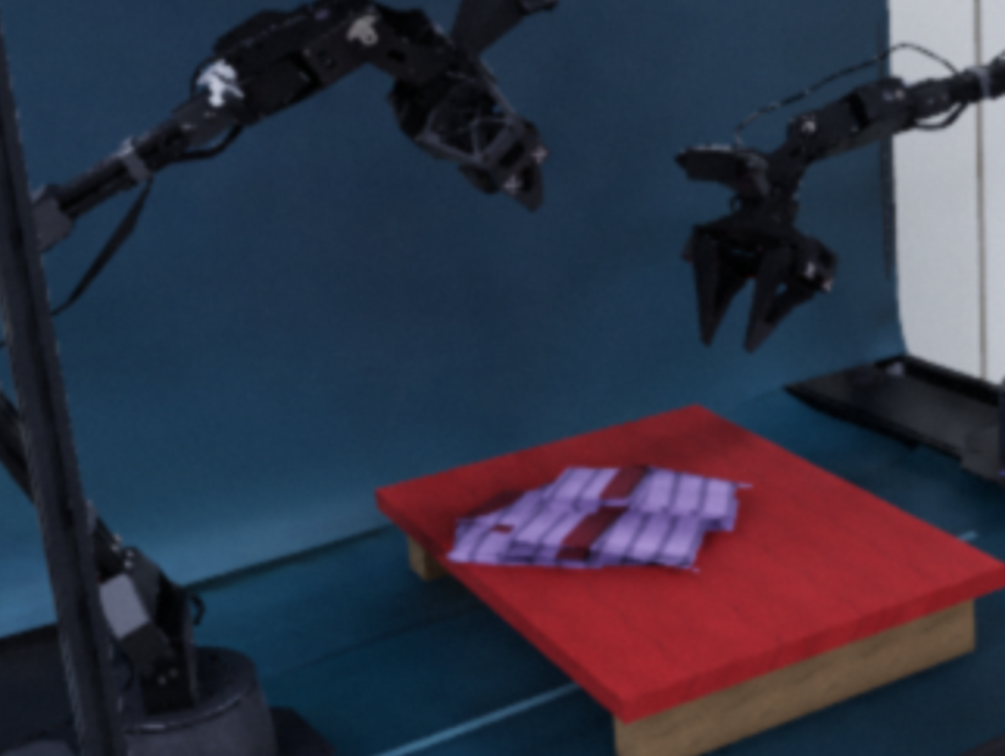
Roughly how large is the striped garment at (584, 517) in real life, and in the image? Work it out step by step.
Physical span ≈ 25.2 cm
Endpoints: (461, 517), (735, 517)
Span in the image = 735 − 461 = 274 px
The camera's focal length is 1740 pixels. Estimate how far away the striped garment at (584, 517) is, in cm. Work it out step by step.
Distance = focal length × physical span ÷ span in the image = 1740 × 25.2 ÷ 274 = 160.0 cm
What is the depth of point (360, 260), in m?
1.75
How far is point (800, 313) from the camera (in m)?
2.11
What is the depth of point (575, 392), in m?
1.94
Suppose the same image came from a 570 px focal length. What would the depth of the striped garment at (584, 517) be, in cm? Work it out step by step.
Distance = focal length × physical span ÷ span in the image = 570 × 25.2 ÷ 274 = 52.4 cm
